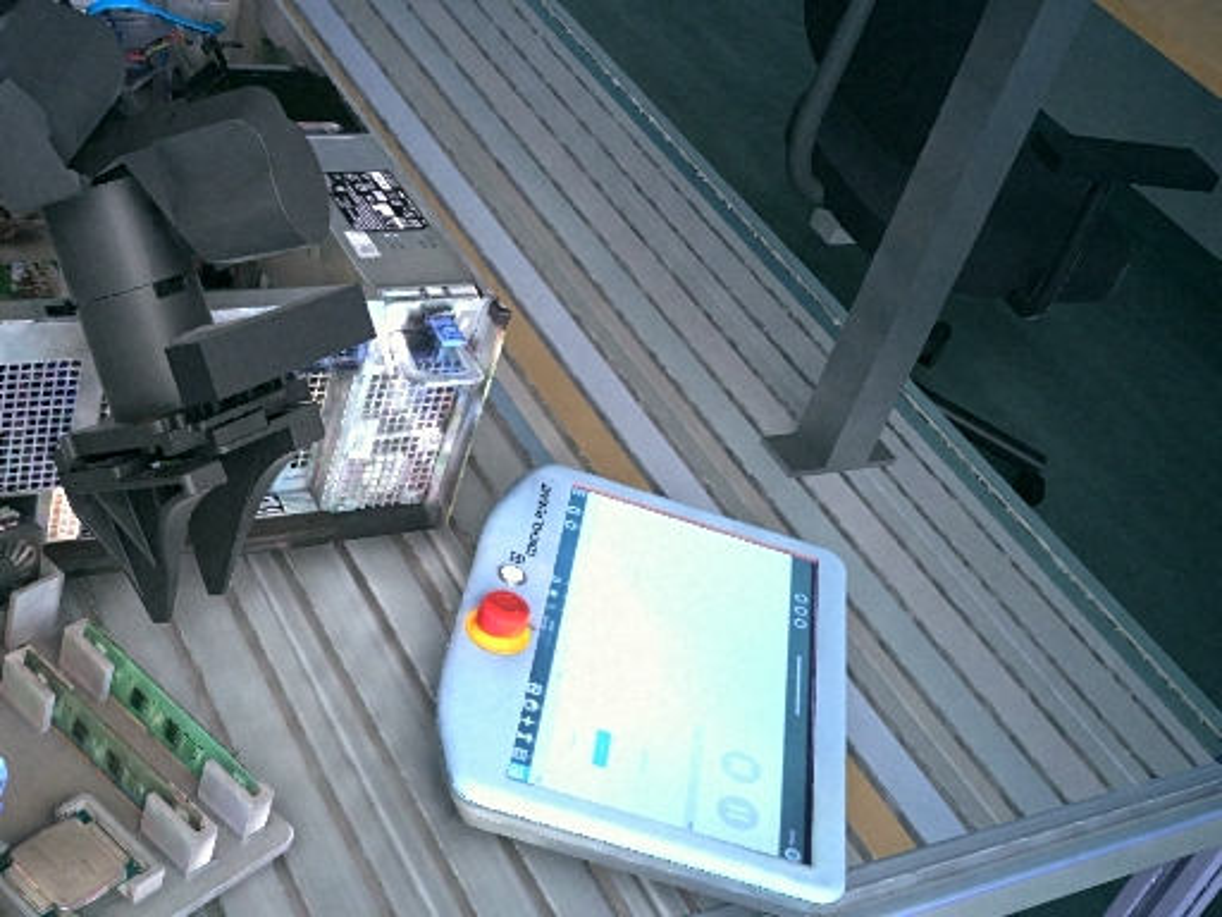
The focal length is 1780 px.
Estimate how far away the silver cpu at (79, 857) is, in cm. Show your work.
Real size ≈ 5.0 cm
Edge pixels: (21, 894), (111, 838)
Size in pixels = √((111 − 21)² + (894 − 838)²) = 106 px
Depth = focal length × real size / size in pixels = 1780 × 5.0 / 106 = 84.0 cm
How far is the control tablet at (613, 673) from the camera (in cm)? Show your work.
Real size ≈ 23.1 cm
Edge pixels: (453, 627), (844, 741)
Size in pixels = √((844 − 453)² + (741 − 627)²) = 407 px
Depth = focal length × real size / size in pixels = 1780 × 23.1 / 407 = 101.0 cm
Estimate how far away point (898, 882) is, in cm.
101.4
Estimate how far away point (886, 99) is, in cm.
241.0
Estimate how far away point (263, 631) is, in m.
1.002
